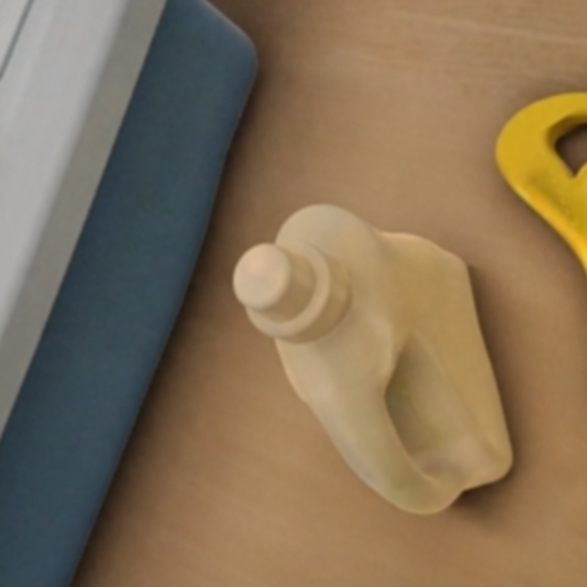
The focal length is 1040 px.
am i right that the cream detergent bottle at pixel <418, 421> is further from camera than the point at <86, 399>
Answer yes or no.
No
Quick check: how far is the cream detergent bottle at pixel <418, 421> from the point at <336, 256>? Use cm.
The Euclidean distance from the cream detergent bottle at pixel <418, 421> to the point at <336, 256> measures 4.3 centimeters.
At what distance from the camera does the point at <581, 169> appear? Use cm.
The depth of the point at <581, 169> is 23.7 centimeters.
Please report the distance between the lens and the point at <457, 148>. Use cm.
Looking through the camera, the point at <457, 148> is about 26.8 centimeters away.
Please report the distance between the lens and the point at <214, 562>. Use cm.
The range from the camera to the point at <214, 562> is 27.8 centimeters.
Looking at this photo, is the point at <214, 119> or the point at <568, 65> farther from where the picture was taken?
Looking at the point at <214, 119> and the point at <568, 65>, the one further back is the point at <214, 119>.
